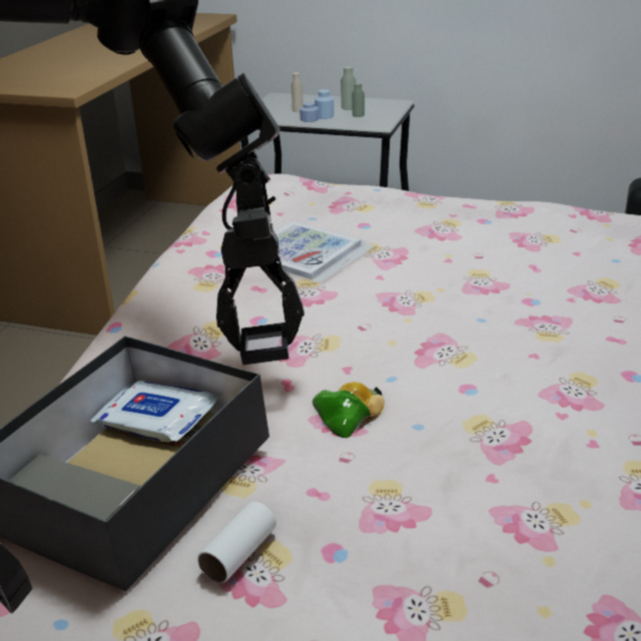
- range the white wet wipes pack at (x=182, y=407) to the point at (x=32, y=211): 1.56 m.
- the point at (x=43, y=472) depth value: 1.13 m.
- distance from camera to the white wet wipes pack at (x=182, y=407): 1.20 m.
- Euclidean distance the white paper roll at (x=238, y=531) to the dark grey box at (x=101, y=545): 0.16 m.
- the dark grey box at (x=101, y=545) distance from lens: 0.98 m.
- depth at the white paper roll at (x=238, y=531): 1.03 m.
